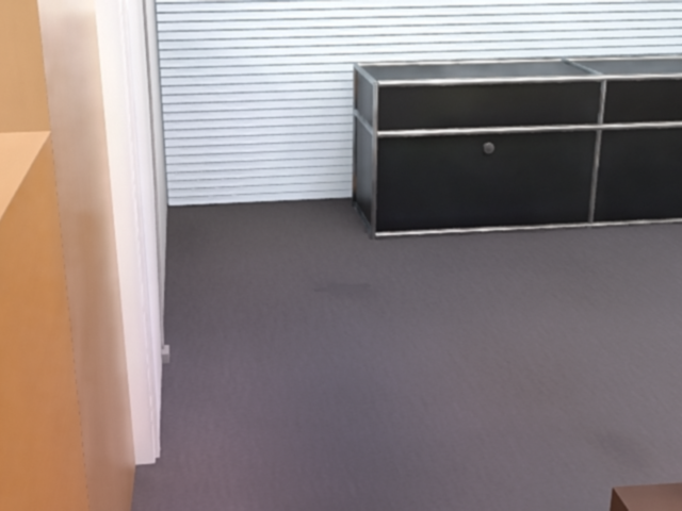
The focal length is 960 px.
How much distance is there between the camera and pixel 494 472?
1852 millimetres

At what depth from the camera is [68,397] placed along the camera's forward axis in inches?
42.16

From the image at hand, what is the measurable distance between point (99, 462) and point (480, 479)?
790 millimetres

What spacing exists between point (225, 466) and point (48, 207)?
0.988 metres

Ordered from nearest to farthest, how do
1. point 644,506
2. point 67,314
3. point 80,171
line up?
point 644,506 → point 67,314 → point 80,171

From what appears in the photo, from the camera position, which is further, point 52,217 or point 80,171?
point 80,171

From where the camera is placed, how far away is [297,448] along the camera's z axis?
75.83 inches

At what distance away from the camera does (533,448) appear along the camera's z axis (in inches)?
76.07

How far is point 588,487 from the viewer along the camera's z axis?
1.808 m

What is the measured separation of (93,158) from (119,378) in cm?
42.3

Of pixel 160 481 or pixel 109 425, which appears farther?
pixel 160 481

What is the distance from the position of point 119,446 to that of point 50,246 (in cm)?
69.6

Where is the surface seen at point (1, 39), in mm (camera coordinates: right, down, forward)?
(-355, -225, 993)

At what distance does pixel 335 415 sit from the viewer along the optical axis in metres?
2.051

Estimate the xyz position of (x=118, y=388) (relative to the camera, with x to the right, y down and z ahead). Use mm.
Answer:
(-380, 227, 1632)

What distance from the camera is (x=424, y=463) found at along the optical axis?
73.95 inches

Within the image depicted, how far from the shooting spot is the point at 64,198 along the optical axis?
3.674 feet

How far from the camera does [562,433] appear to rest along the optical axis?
1.987 m

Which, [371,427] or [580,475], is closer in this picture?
[580,475]

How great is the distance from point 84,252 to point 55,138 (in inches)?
10.01

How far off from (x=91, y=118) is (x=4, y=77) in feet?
1.412

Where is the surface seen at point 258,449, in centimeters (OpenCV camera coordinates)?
(-16.6, 39.1, 192.1)

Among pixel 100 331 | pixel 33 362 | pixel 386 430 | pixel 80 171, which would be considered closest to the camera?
pixel 33 362
